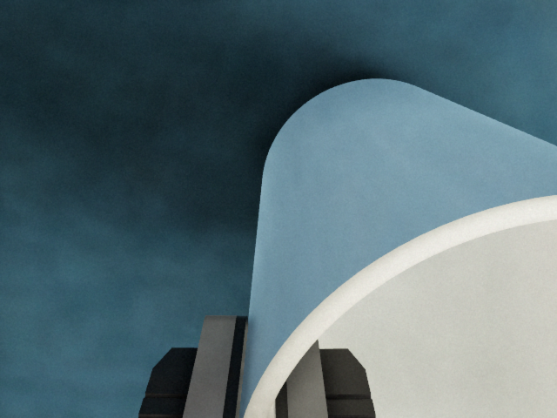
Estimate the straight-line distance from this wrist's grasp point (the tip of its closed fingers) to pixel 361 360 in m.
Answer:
0.059

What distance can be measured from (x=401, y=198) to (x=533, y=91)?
0.435ft

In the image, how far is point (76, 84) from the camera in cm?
17.6

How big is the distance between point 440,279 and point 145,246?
0.094 m

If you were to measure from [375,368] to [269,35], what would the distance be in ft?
0.318

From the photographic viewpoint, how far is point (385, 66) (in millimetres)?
181

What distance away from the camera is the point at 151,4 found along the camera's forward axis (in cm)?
16.9

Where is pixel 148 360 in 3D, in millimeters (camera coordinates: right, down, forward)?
(-47, 54, 219)

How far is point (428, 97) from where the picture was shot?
132 millimetres

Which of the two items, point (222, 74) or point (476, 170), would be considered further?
point (222, 74)

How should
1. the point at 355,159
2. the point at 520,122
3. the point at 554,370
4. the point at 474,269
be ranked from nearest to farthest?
the point at 355,159
the point at 554,370
the point at 474,269
the point at 520,122

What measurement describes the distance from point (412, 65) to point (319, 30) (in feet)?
0.100

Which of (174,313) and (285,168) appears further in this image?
(174,313)

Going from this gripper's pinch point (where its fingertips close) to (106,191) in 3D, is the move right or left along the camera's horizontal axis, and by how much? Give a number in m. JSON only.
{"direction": "left", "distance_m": 0.051}

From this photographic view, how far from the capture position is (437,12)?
0.578ft

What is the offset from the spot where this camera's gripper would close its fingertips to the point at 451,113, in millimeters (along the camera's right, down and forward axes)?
(35, -46, 16)

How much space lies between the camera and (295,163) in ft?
0.410

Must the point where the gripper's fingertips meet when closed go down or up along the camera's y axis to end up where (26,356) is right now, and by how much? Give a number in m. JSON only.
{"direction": "down", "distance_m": 0.023}

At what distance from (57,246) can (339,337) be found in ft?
0.325

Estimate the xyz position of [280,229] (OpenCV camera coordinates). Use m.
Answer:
(0.000, 0.004, 0.104)

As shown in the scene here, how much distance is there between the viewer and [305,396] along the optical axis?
0.079m

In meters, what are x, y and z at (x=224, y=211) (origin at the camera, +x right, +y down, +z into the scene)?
(-0.018, 0.001, 0.197)

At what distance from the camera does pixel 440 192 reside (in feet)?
0.244

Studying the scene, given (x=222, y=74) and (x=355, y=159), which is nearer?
(x=355, y=159)

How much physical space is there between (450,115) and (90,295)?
0.466ft

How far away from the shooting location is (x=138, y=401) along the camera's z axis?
22.6cm

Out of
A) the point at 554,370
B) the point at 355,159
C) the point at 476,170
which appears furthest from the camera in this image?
the point at 554,370
